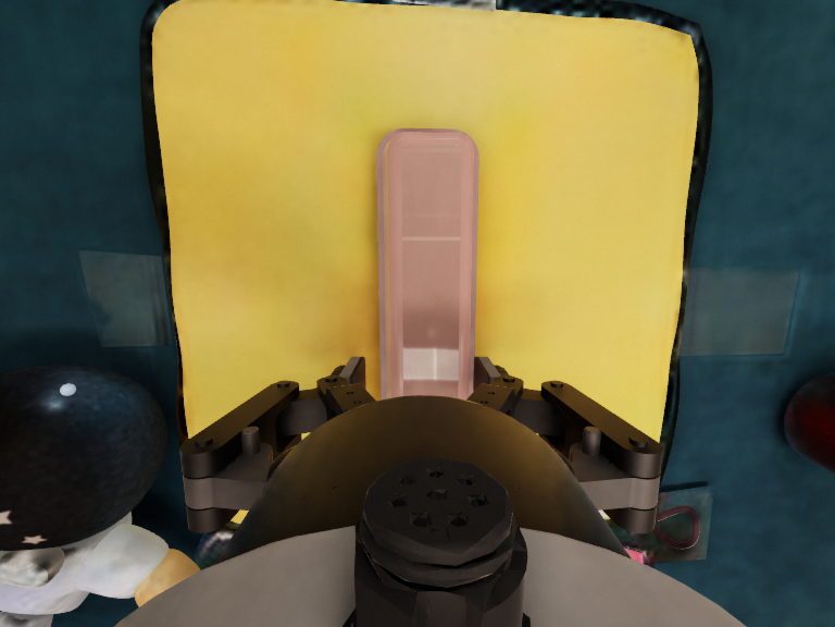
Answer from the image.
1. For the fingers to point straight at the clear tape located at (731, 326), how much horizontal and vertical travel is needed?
Right 18.8 centimetres and up 2.1 centimetres.
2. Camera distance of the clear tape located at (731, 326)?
~23.6 centimetres.
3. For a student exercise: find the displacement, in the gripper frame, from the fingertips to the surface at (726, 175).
Right 17.4 centimetres, up 10.7 centimetres and forward 3.1 centimetres.
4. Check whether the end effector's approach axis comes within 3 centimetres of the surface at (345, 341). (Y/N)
N.
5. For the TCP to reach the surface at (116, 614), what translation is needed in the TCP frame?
Left 19.0 centimetres, down 16.0 centimetres and forward 1.2 centimetres.
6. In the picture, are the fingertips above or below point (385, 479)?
Above.
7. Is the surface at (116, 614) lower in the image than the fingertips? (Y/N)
Y.
